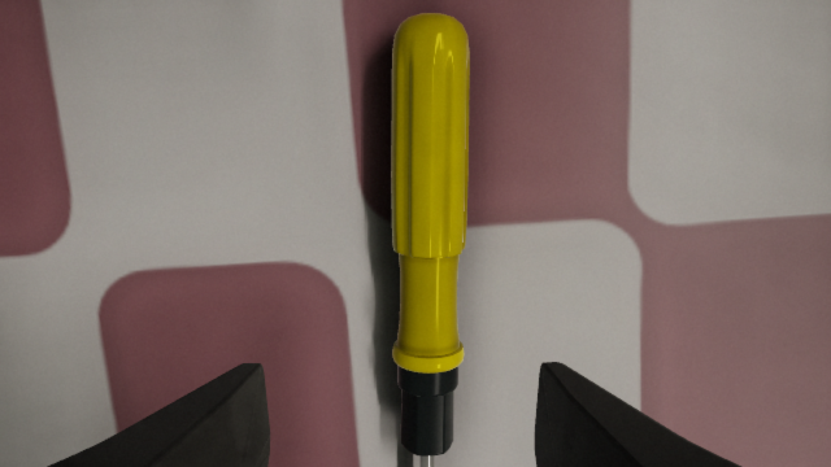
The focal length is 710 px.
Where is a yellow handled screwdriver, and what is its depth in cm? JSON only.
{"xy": [427, 183], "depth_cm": 15.5}
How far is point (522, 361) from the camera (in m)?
0.18
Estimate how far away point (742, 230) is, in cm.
17.4
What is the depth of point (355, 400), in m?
0.19
